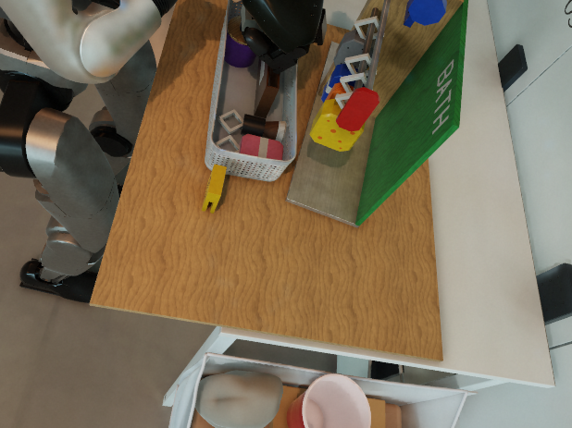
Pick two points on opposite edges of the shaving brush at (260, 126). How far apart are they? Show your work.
Physical span ≈ 8.4 cm
Edges: (217, 118), (285, 131)
Span in pixels = √((285 - 217)² + (131 - 118)²) = 69 px
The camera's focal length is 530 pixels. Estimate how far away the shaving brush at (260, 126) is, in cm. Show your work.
Depth = focal length · physical span / span in pixels = 530 · 8.4 / 69 = 64.5 cm
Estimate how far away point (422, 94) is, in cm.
56.4
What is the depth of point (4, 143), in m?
0.642
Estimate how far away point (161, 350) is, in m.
1.223
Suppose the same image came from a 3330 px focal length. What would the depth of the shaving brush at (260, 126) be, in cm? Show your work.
Depth = focal length · physical span / span in pixels = 3330 · 8.4 / 69 = 405.4 cm
